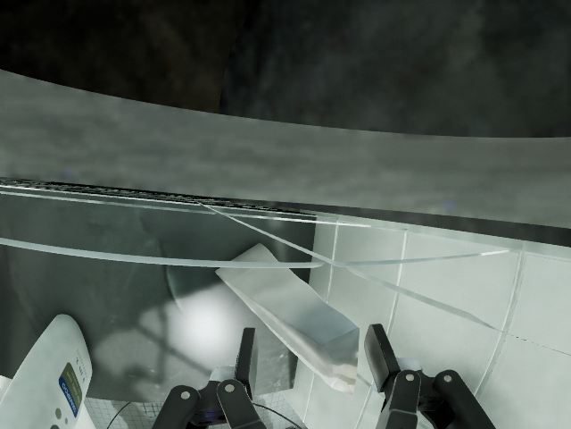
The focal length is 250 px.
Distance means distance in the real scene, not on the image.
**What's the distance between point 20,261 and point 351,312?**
~0.289m.

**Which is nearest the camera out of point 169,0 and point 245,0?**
Point 169,0.

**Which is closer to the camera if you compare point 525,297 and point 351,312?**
Point 525,297.

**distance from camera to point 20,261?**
~0.123m.

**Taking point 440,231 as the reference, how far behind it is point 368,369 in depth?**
~0.032m.

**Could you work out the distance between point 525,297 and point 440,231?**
~0.061m.

